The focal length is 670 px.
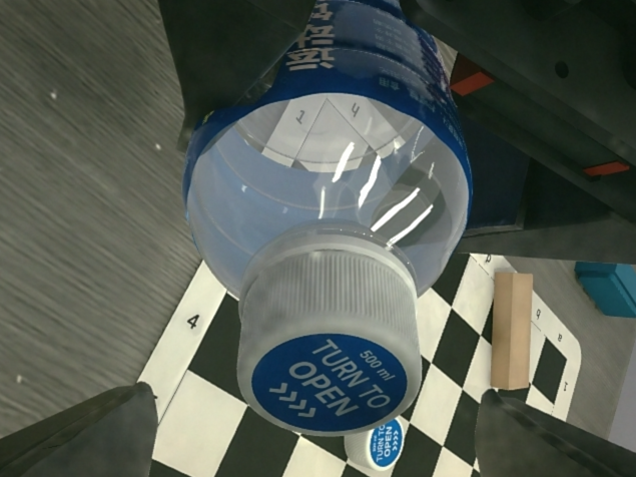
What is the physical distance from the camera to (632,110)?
9.6 centimetres

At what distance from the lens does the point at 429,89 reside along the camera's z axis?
0.13m

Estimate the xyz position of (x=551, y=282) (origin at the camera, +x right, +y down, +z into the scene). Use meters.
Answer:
(0.171, 0.032, 0.489)

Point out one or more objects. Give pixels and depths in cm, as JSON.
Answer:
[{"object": "tan wooden block", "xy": [510, 311], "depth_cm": 42.2}]

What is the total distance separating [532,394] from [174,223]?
30.6 cm

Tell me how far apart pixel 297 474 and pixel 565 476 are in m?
0.26

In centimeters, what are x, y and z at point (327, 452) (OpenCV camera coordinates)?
(0.4, 10.6, 33.2)

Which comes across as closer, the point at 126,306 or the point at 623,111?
the point at 623,111

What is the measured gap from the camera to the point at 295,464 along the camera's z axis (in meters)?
0.32

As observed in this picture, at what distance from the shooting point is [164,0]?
0.325 ft

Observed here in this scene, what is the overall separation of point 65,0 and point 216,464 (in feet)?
0.64

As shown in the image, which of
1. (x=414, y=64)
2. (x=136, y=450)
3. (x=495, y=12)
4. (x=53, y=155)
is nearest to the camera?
(x=495, y=12)

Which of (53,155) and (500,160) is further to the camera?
(53,155)

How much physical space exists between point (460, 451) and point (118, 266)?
0.829 feet

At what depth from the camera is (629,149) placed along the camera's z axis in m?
0.10

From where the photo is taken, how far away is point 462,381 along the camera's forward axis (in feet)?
1.35

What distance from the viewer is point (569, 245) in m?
0.13

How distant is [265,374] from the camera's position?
0.343 feet
